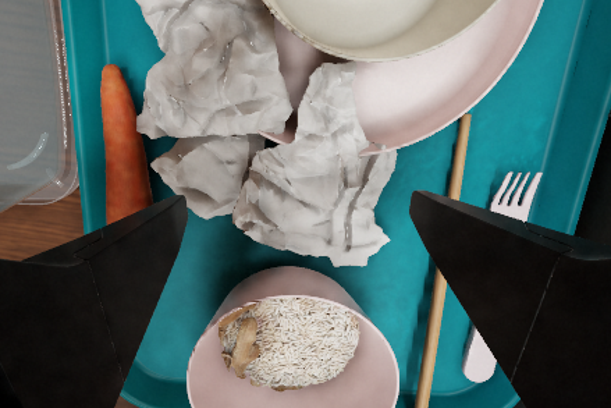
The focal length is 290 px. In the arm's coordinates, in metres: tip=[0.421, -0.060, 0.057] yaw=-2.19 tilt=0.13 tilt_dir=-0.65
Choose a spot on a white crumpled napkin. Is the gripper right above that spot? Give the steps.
White crumpled napkin: at (295, 188)
Spot straight below the gripper: (289, 174)
Gap right in the image ≈ 0.003 m
Gap up in the image ≈ -0.008 m
Image right, in the arm's axes = (cos(yaw), sin(yaw)) = (cos(-2.19), sin(-2.19)) = (-0.580, -0.814)
Image up, in the arm's axes = (-sin(yaw), cos(yaw)) = (0.814, -0.580)
Move = gap right × image right + gap up × image up = 0.003 × (-0.580, -0.814) + (-0.008) × (0.814, -0.580) = (-0.008, 0.002) m
Goal = tip + move = (0.421, -0.060) + (-0.008, 0.002) = (0.413, -0.058) m
Distance to move = √((-0.008)² + 0.002²) = 0.008 m
Lined up (within 0.02 m)? 0.008 < 0.02, so yes
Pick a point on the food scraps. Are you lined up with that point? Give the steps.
Food scraps: at (244, 351)
Spot straight below the gripper: (289, 174)
Gap right in the image ≈ -0.033 m
Gap up in the image ≈ -0.126 m
Image right, in the arm's axes = (cos(yaw), sin(yaw)) = (cos(-2.19), sin(-2.19)) = (-0.580, -0.814)
Image up, in the arm's axes = (-sin(yaw), cos(yaw)) = (0.814, -0.580)
Move = gap right × image right + gap up × image up = -0.033 × (-0.580, -0.814) + (-0.126) × (0.814, -0.580) = (-0.083, 0.100) m
Goal = tip + move = (0.421, -0.060) + (-0.083, 0.100) = (0.338, 0.040) m
Distance to move = √((-0.083)² + 0.100²) = 0.130 m
Lined up (within 0.02 m)? 0.130 ≥ 0.02, so no
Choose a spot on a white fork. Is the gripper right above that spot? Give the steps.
White fork: at (501, 208)
Spot straight below the gripper: (289, 174)
Gap right in the image ≈ 0.136 m
Gap up in the image ≈ -0.032 m
Image right, in the arm's axes = (cos(yaw), sin(yaw)) = (cos(-2.19), sin(-2.19)) = (-0.580, -0.814)
Image up, in the arm's axes = (-sin(yaw), cos(yaw)) = (0.814, -0.580)
Move = gap right × image right + gap up × image up = 0.136 × (-0.580, -0.814) + (-0.032) × (0.814, -0.580) = (-0.105, -0.092) m
Goal = tip + move = (0.421, -0.060) + (-0.105, -0.092) = (0.316, -0.152) m
Distance to move = √((-0.105)² + (-0.092)²) = 0.140 m
Lined up (within 0.02 m)? 0.140 ≥ 0.02, so no
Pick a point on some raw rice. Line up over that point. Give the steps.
Raw rice: at (260, 365)
Spot straight below the gripper: (289, 174)
Gap right in the image ≈ -0.022 m
Gap up in the image ≈ -0.146 m
Image right, in the arm's axes = (cos(yaw), sin(yaw)) = (cos(-2.19), sin(-2.19)) = (-0.580, -0.814)
Image up, in the arm's axes = (-sin(yaw), cos(yaw)) = (0.814, -0.580)
Move = gap right × image right + gap up × image up = -0.022 × (-0.580, -0.814) + (-0.146) × (0.814, -0.580) = (-0.106, 0.103) m
Goal = tip + move = (0.421, -0.060) + (-0.106, 0.103) = (0.315, 0.043) m
Distance to move = √((-0.106)² + 0.103²) = 0.148 m
Lined up already (within 0.02 m)? 0.148 ≥ 0.02, so no
